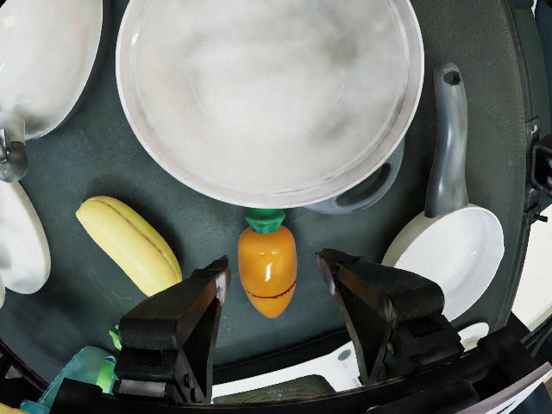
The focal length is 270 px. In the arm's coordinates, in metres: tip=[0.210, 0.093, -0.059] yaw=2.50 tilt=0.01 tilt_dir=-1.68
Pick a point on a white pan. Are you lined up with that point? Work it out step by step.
White pan: pixel (471, 238)
Where the gripper would land: (270, 238)
Gap right in the image: about 0.171 m
Gap up in the image: about -0.021 m
Image right, in the arm's axes = (cos(yaw), sin(yaw)) = (cos(2.50), sin(2.50)) = (-0.801, 0.598)
Image up, in the arm's axes = (-sin(yaw), cos(yaw)) = (-0.598, -0.801)
Move = gap right * image right + gap up * image up = 0.171 * (-0.801, 0.598) + (-0.021) * (-0.598, -0.801) = (-0.124, 0.119) m
New position = tip + move = (0.210, 0.093) + (-0.124, 0.119) = (0.086, 0.212) m
Length of the move = sqrt((-0.124)^2 + 0.119^2) = 0.172 m
Lined up (within 0.02 m)? 0.172 >= 0.02, so no
